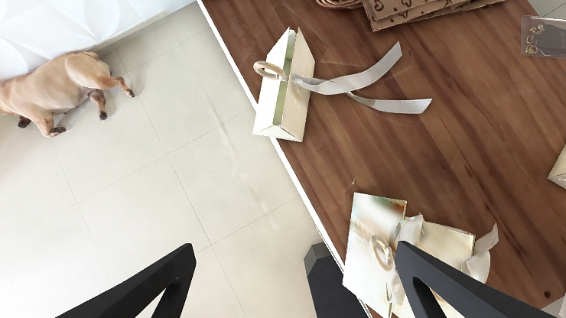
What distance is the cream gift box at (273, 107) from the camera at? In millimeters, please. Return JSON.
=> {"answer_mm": 252}
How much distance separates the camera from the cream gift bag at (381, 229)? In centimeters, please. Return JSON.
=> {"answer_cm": 25.0}
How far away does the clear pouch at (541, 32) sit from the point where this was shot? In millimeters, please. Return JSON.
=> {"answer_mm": 311}
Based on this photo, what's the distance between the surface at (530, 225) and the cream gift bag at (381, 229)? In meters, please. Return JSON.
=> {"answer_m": 0.230}
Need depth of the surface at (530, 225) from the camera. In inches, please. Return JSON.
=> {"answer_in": 11.4}
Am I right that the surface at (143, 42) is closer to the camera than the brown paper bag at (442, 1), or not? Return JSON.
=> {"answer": false}
